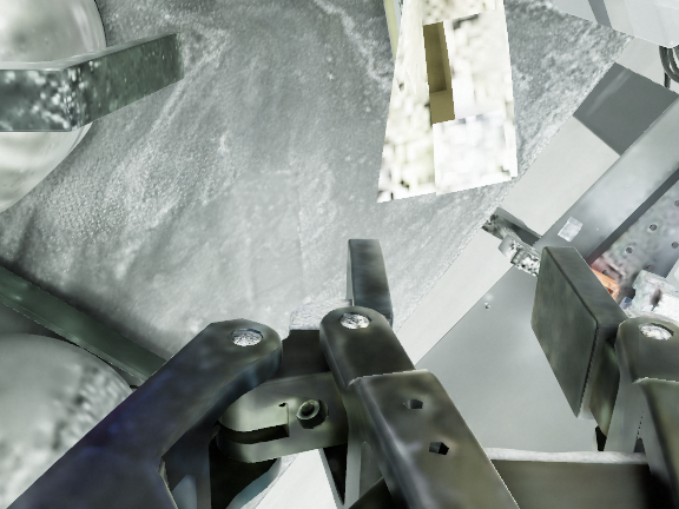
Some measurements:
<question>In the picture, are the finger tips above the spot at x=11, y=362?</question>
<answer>yes</answer>
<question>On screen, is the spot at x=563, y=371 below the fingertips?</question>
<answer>yes</answer>
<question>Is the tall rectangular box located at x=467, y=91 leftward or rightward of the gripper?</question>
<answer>right</answer>
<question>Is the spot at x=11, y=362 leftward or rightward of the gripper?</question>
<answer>left</answer>
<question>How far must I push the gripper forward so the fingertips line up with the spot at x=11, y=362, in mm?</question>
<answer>223 millimeters</answer>
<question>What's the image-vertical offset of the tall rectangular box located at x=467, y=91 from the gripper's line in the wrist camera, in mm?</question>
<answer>20 millimeters up</answer>
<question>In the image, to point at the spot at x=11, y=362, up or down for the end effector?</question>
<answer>down</answer>
